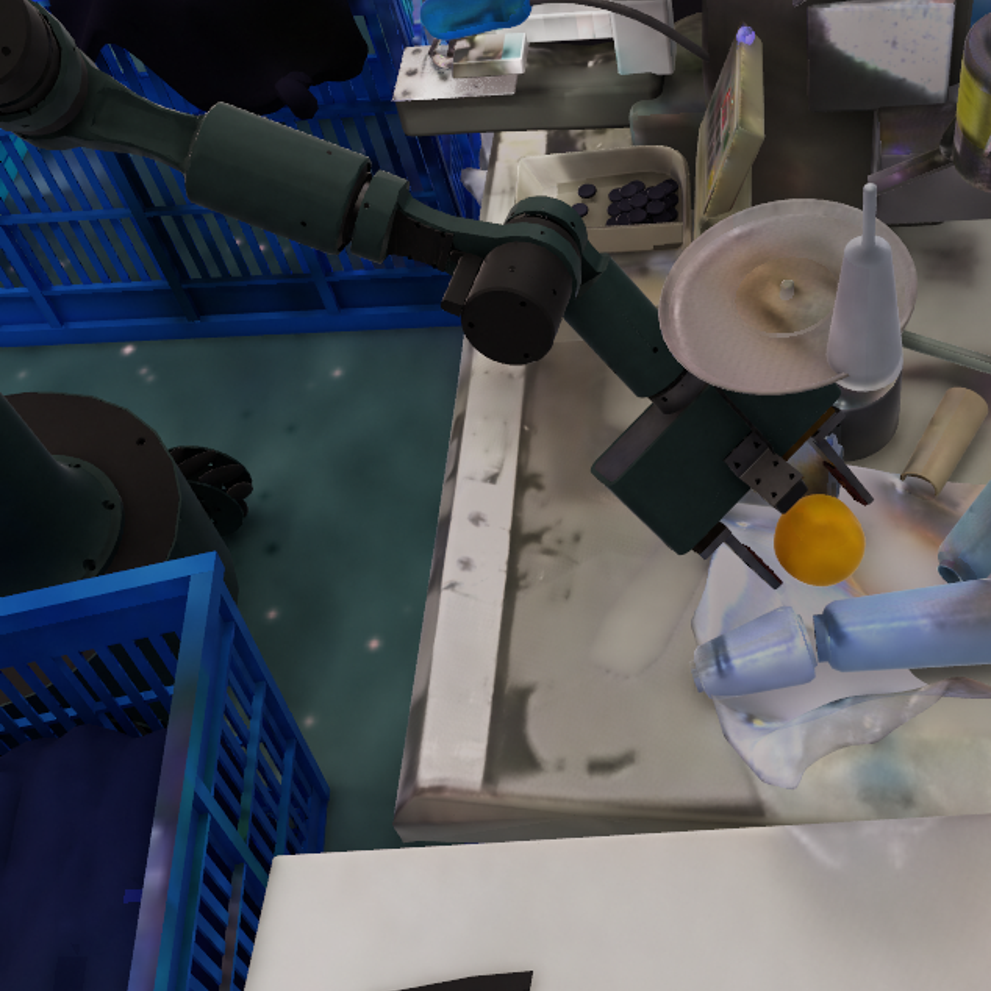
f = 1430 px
Prompt: Is the breadth of the cardboard core at 963,425 smaller than 2 cm? True or false?
Response: False

Prompt: Between the blue crate at 300,294 and the orange at 815,536, which is at greater depth?
Response: The blue crate lies farther out.

Prompt: To grasp the pale blue tapered cylinder at 741,666, what opening width is needed?
Response: Around 4.6 cm, I'd say.

